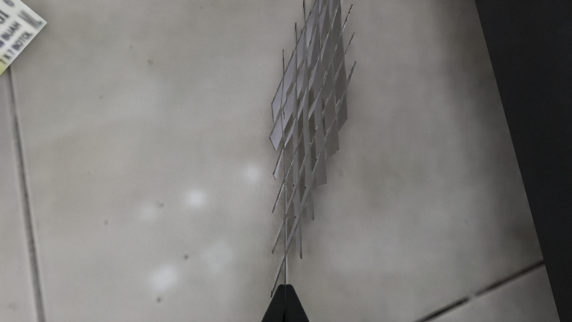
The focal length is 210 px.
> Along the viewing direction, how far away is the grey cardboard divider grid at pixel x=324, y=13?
13.7 centimeters.
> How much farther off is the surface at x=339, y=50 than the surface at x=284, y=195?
2.4 centimeters.
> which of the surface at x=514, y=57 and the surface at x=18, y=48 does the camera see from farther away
The surface at x=18, y=48.
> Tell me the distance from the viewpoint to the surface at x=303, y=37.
13.5 centimeters.
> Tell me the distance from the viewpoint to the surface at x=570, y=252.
9.6 centimeters.
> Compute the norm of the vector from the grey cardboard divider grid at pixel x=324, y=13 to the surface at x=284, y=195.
11.9 centimeters.
